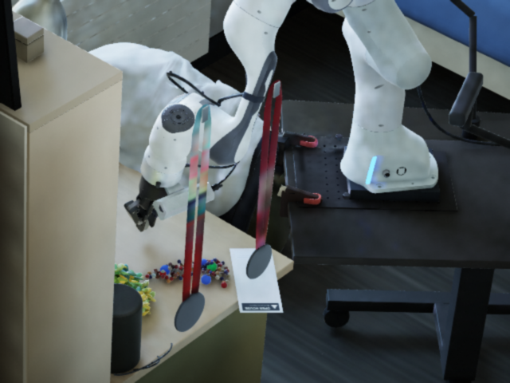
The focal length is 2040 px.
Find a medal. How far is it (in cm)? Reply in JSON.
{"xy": [256, 262], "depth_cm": 407.4}
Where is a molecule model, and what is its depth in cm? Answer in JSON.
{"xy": [210, 266], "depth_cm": 435.4}
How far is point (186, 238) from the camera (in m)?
3.83
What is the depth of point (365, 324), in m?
5.44
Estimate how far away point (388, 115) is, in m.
4.54
